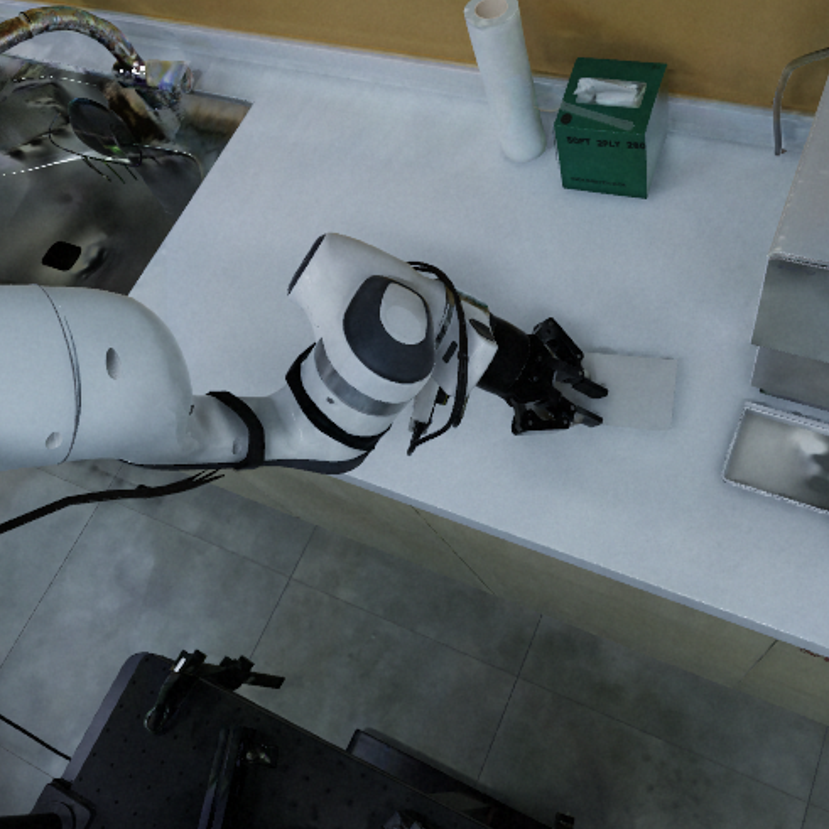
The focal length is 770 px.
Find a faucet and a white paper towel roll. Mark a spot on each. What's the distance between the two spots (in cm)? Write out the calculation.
Faucet: pixel (152, 80), depth ≈ 115.4 cm
White paper towel roll: pixel (487, 17), depth ≈ 91.8 cm
Offset across the image ≈ 50.6 cm
Depth offset = 115.4 − 91.8 = 23.6 cm
Straight-line distance = √(offset across the image² + depth offset²) = √(50.6² + 23.6²) = 55.8 cm
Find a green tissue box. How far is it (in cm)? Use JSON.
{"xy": [613, 152], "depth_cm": 94.4}
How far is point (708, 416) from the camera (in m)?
0.86
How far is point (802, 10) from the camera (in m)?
0.84
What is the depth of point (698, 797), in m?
1.46
